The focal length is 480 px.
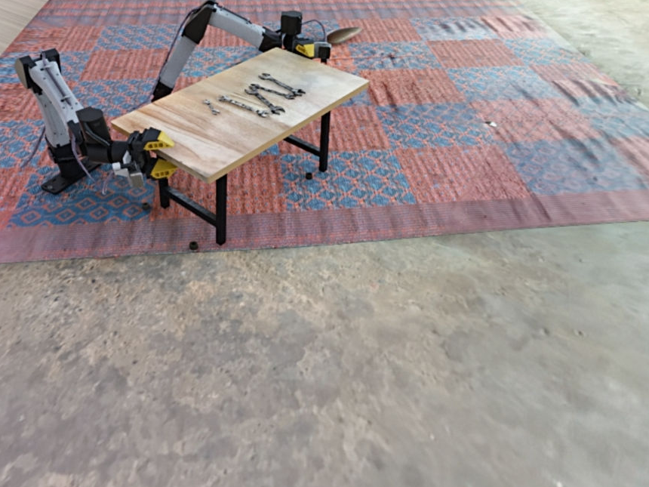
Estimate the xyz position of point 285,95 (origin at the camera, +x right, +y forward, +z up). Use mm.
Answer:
(-110, 1344, 415)

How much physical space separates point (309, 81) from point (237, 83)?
0.691ft

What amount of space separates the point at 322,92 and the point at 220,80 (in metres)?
0.307

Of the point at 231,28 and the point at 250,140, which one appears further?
the point at 231,28

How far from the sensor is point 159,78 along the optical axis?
1671 millimetres

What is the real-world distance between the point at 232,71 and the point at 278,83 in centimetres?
16.9

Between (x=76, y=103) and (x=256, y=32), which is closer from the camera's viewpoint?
(x=76, y=103)

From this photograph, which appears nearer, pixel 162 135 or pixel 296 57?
pixel 162 135

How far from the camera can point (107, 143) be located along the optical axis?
1090 mm

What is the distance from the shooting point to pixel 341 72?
1.473 m

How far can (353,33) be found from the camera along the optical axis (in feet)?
7.835

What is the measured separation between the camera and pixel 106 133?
1.081m

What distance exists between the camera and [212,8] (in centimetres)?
151.8

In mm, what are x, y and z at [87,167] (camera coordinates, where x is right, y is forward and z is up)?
(-778, 1531, 249)

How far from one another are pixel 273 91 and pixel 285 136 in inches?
8.25

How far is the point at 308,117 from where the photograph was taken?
50.04 inches

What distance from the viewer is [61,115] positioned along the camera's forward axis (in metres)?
1.146

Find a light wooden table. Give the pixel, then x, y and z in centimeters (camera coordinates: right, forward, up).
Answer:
(210, 160), at (-26.8, 110.9, 19.5)
